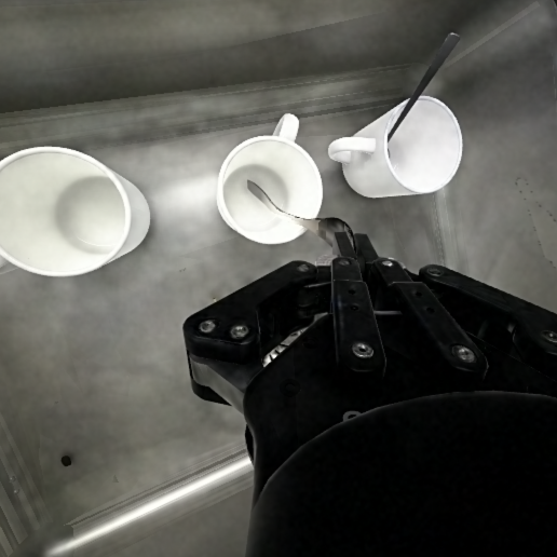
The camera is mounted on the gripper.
(1) Figure out whether the utensil at column 446, row 44 lies left or right of the hand.
Solution: right
(2) Figure out whether the white mug at column 21, row 197 lies left or right of the hand.
Solution: left
(3) After a 11 cm push forward along its pointing axis, is the end effector still shy of the utensil at column 446, row 44? Answer yes or no.
Solution: no
